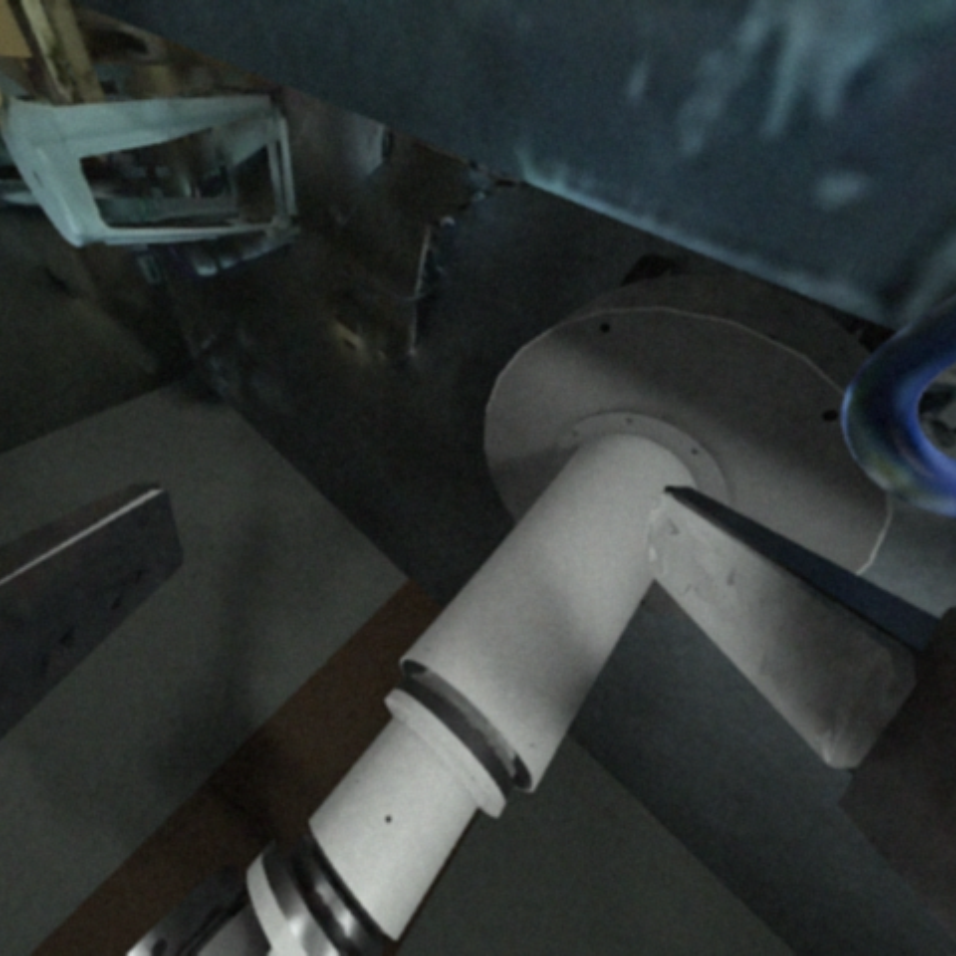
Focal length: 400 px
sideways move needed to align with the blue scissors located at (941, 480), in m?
Right 0.106m

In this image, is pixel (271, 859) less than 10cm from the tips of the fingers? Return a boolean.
False

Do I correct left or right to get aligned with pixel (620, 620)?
Right

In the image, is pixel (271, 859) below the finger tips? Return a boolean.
True

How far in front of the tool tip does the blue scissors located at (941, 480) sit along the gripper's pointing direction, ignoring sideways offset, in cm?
Approx. 0.8cm

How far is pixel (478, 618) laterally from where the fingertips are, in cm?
Right 5.1cm

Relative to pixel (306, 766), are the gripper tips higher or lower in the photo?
Higher

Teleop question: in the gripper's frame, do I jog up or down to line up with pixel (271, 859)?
Down

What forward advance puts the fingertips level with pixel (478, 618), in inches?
Approx. 9.6in

